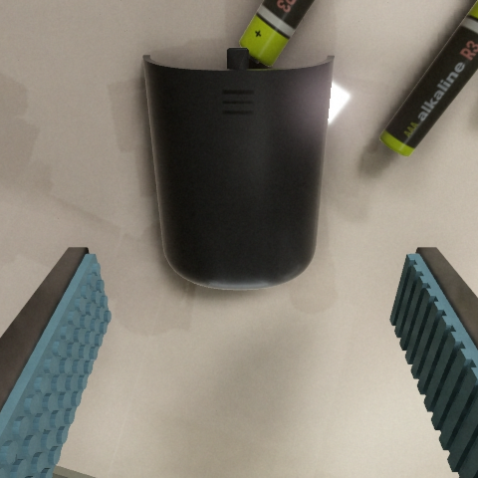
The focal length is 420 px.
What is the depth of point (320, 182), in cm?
12.4
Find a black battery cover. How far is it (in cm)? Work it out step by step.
Location: (258, 182)
Edges: (154, 168), (323, 168)
Apparent span = 323 - 154 = 169 px
True span ≈ 4.8 cm
Distance = focal length × true span / apparent span = 420 × 4.8 / 169 = 11.9 cm
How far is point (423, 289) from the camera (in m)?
0.094
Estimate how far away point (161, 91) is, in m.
0.104
